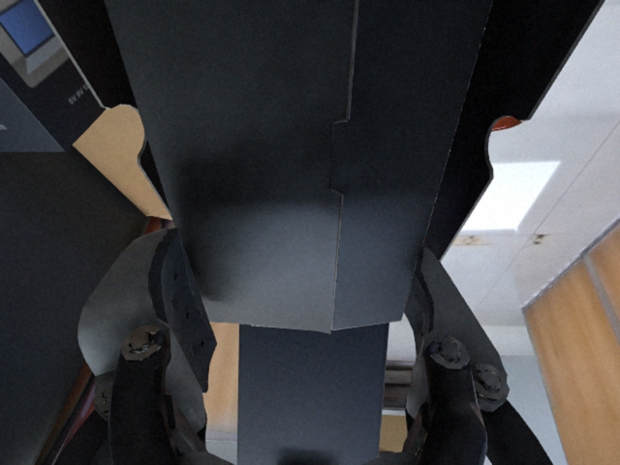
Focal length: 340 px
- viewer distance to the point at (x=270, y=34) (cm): 8
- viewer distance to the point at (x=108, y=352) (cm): 8
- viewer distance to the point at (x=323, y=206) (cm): 10
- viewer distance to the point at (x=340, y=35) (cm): 7
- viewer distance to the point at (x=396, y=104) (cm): 9
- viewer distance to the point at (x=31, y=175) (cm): 25
